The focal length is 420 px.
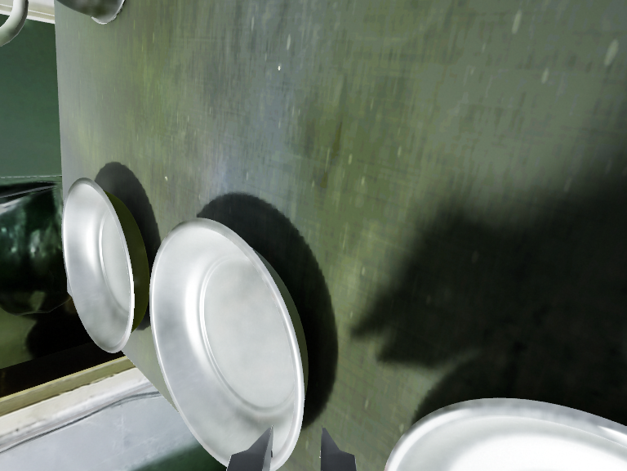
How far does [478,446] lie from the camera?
0.184 m

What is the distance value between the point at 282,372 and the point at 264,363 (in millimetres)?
18

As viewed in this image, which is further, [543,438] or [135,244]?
[135,244]

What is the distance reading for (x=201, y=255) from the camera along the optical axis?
0.309 metres

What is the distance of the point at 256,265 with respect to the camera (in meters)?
0.229

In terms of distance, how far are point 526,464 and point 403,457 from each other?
0.049m

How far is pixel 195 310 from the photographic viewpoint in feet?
1.090

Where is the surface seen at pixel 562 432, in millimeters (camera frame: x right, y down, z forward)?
(93, 74, 159)

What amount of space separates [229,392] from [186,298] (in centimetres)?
7.8

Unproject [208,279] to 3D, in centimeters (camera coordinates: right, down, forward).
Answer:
(-7.9, 3.3, 31.9)

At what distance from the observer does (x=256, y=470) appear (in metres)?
0.147

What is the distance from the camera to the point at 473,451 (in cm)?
18.6

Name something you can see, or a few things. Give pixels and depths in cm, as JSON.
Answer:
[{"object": "large steel plate", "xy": [220, 392], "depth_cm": 32.2}]

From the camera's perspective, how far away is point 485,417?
16.0 cm

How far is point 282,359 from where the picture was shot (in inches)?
10.71

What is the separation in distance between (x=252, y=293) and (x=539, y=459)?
181mm

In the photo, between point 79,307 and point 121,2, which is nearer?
point 121,2

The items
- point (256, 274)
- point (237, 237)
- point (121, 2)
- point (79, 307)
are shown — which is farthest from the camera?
point (79, 307)
